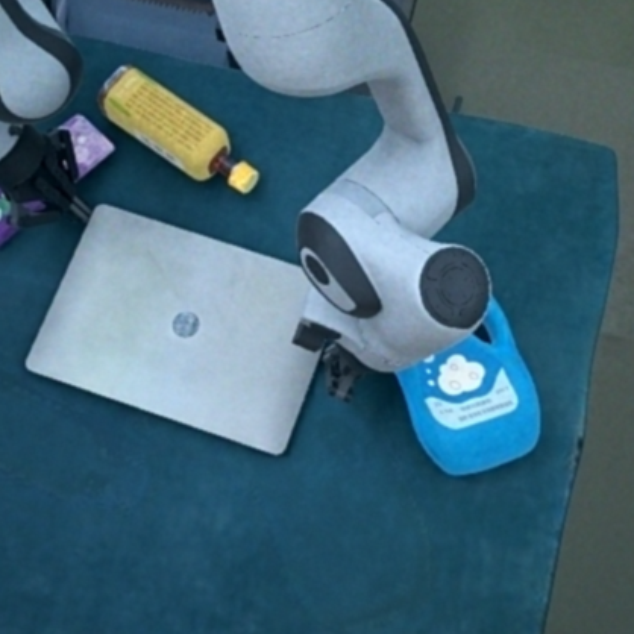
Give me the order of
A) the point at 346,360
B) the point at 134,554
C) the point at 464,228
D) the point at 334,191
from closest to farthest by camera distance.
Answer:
the point at 334,191
the point at 346,360
the point at 134,554
the point at 464,228

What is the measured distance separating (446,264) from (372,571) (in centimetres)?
40.7

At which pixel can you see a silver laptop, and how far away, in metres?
[232, 310], 1.383 metres

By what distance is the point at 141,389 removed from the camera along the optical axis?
1357 millimetres

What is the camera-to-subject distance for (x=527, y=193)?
1435 mm

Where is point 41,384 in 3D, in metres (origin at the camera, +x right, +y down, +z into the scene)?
(-0.304, 0.074, 1.378)

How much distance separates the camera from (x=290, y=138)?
1.468 m

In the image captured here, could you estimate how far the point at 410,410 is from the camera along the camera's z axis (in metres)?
1.320

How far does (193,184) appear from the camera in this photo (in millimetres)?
1453

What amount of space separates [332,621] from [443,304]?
1.372 feet

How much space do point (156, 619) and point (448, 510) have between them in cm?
32.4

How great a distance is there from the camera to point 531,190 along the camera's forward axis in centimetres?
143.6

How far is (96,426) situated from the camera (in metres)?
1.359

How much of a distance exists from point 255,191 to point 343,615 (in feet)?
1.613

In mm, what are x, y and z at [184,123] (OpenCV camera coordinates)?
(-150, -219, 1412)

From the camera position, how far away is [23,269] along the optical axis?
56.07 inches

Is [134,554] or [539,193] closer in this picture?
[134,554]

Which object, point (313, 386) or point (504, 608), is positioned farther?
point (313, 386)
